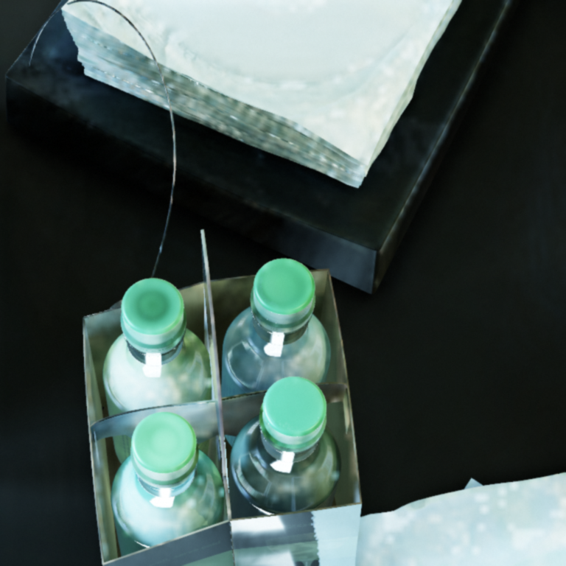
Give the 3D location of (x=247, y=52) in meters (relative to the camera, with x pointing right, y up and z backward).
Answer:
(-0.018, 0.115, -0.754)

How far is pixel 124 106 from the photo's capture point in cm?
78.7

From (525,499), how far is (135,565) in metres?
0.21

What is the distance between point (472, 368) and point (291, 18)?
0.657 feet

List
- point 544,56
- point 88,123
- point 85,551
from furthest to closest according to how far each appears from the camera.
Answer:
1. point 544,56
2. point 88,123
3. point 85,551

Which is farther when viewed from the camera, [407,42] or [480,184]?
[480,184]

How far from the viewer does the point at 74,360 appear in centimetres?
76.6

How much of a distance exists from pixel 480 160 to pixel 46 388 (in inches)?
10.46

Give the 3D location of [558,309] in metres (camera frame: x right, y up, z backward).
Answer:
(0.144, -0.014, -0.791)

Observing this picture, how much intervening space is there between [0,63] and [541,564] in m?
0.40

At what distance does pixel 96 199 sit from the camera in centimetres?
80.5

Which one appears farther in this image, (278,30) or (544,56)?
(544,56)

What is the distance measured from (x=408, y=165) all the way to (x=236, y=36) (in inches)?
4.35

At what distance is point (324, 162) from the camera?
0.76m

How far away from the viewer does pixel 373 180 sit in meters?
0.77

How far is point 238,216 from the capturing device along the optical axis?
2.577 ft

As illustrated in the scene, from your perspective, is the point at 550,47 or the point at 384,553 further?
the point at 550,47

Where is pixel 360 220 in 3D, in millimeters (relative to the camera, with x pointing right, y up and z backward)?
(39, 31, -761)

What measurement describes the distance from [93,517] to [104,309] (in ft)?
0.36

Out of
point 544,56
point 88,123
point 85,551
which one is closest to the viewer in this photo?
point 85,551

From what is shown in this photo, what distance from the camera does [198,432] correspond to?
2.200 feet

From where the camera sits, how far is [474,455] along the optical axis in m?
0.76

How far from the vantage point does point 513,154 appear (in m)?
0.83
